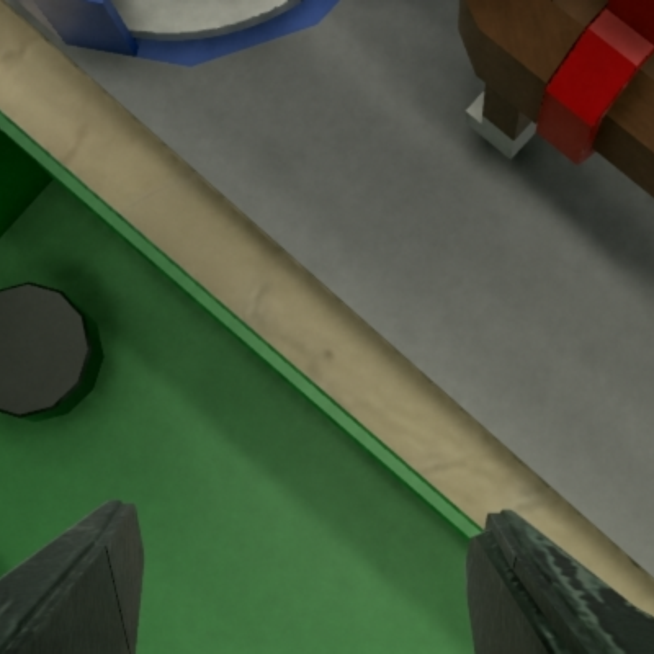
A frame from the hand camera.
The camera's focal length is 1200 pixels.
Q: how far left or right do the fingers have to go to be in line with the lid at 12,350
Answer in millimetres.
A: left by 92 millimeters
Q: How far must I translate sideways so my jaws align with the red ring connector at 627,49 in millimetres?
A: right by 75 millimeters
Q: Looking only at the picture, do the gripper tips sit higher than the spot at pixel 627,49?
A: no
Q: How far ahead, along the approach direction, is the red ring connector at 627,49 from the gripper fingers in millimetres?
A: 160 millimeters
